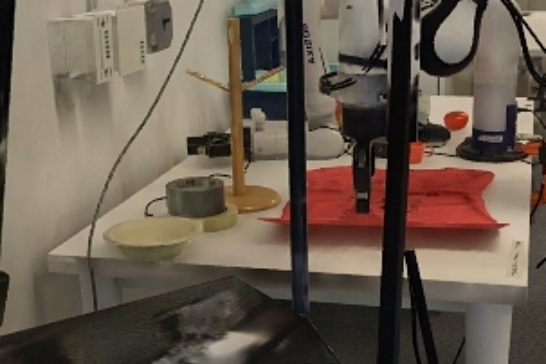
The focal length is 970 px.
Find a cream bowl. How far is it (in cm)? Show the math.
Position in the image: (139, 238)
Endpoints: (104, 238), (191, 238)
Span in pixels = 191 - 104 = 87 px
True span: about 13.8 cm
Distance from the camera = focal length * true span / span in pixels = 970 * 13.8 / 87 = 153.9 cm
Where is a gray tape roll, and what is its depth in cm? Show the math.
Position in the image: (179, 200)
Endpoints: (166, 197), (224, 197)
Span in pixels = 224 - 166 = 58 px
True span: about 10.2 cm
Distance from the camera = focal length * true span / span in pixels = 970 * 10.2 / 58 = 170.6 cm
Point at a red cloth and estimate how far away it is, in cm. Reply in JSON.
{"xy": [431, 199], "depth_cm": 182.6}
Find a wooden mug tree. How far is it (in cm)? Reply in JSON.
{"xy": [253, 197], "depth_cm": 184.3}
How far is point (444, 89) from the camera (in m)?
2.985
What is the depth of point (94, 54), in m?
1.629
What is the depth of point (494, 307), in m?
1.460
